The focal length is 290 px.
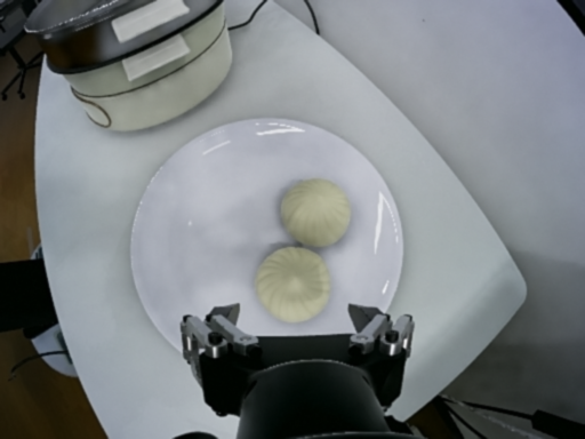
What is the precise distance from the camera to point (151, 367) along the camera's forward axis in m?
0.27

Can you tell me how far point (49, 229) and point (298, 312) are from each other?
0.38 m

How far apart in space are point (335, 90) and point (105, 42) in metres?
0.34

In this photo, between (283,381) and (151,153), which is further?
(151,153)

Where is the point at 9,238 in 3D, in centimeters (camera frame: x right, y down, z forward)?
(-156.5, 10.4, 103.8)

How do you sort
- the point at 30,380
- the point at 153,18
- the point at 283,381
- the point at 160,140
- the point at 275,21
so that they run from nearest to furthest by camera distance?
the point at 283,381, the point at 153,18, the point at 160,140, the point at 275,21, the point at 30,380

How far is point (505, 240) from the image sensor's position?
13.68 inches

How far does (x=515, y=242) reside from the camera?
12.96 inches

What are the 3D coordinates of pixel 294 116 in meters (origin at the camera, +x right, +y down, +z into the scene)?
(0.002, -0.150, 0.399)

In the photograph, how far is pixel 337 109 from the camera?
16.05 inches

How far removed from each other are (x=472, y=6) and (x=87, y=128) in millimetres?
586

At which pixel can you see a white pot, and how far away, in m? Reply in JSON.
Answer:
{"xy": [174, 49], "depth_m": 0.263}

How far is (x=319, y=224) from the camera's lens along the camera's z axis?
0.29 metres

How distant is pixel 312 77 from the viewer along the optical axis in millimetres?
433

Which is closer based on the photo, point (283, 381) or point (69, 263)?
point (283, 381)

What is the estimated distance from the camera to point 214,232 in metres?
0.32

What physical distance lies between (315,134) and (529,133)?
0.27 metres

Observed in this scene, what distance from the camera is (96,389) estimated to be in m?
0.25

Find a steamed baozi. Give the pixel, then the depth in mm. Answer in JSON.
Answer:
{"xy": [305, 216], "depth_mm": 290}
